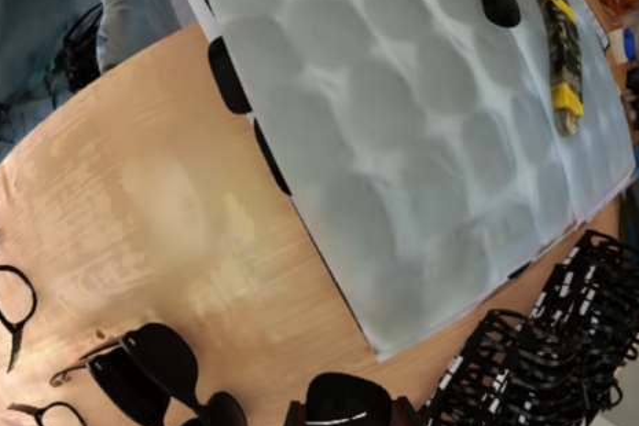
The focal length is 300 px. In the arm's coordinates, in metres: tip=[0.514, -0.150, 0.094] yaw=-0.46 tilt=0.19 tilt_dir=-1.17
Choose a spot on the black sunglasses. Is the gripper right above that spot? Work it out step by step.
Black sunglasses: pixel (172, 362)
Where the gripper would land: (320, 334)
Offset right in the picture ≈ -0.114 m
Offset up in the picture ≈ -0.006 m
Picture right, in the arm's axes = (cos(yaw), sin(yaw)) = (cos(-0.46), sin(-0.46)) = (0.896, -0.444)
Picture up, in the arm's axes = (-sin(yaw), cos(yaw)) = (0.444, 0.896)
Move = offset right × picture right + offset up × picture up = -0.114 × (0.896, -0.444) + (-0.006) × (0.444, 0.896) = (-0.105, 0.045) m
Goal = tip + move = (0.514, -0.150) + (-0.105, 0.045) = (0.409, -0.105) m
Length of the move = √((-0.105)² + 0.045²) = 0.114 m
Lined up (within 0.02 m)? 0.114 ≥ 0.02, so no
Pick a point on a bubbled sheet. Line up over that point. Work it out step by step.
Bubbled sheet: pixel (388, 10)
Where the gripper would land: (320, 334)
Offset right in the picture ≈ 0.034 m
Offset up in the picture ≈ 0.232 m
Picture right, in the arm's axes = (cos(yaw), sin(yaw)) = (cos(-0.46), sin(-0.46)) = (0.896, -0.444)
Picture up, in the arm's axes = (-sin(yaw), cos(yaw)) = (0.444, 0.896)
Move = offset right × picture right + offset up × picture up = 0.034 × (0.896, -0.444) + 0.232 × (0.444, 0.896) = (0.133, 0.193) m
Goal = tip + move = (0.514, -0.150) + (0.133, 0.193) = (0.647, 0.043) m
Length of the move = √(0.133² + 0.193²) = 0.234 m
Already lined up (within 0.02 m)? 0.234 ≥ 0.02, so no
